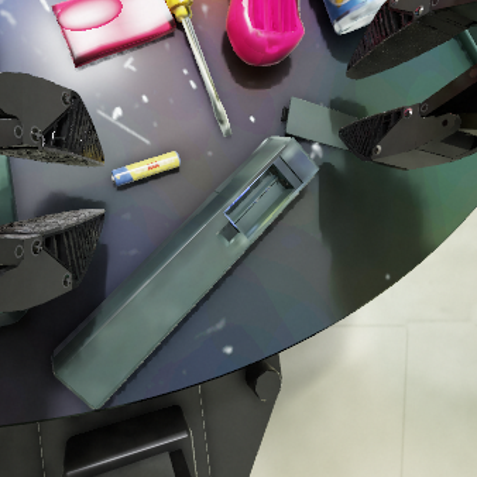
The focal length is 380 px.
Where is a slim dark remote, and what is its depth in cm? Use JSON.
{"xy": [109, 339], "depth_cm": 21.7}
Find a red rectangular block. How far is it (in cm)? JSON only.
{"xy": [86, 24], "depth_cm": 23.4}
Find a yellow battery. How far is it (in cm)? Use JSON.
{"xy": [165, 162], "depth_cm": 24.3}
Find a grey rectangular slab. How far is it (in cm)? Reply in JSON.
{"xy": [314, 127], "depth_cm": 28.5}
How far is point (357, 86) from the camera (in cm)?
30.5
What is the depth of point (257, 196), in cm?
25.7
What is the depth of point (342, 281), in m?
0.290
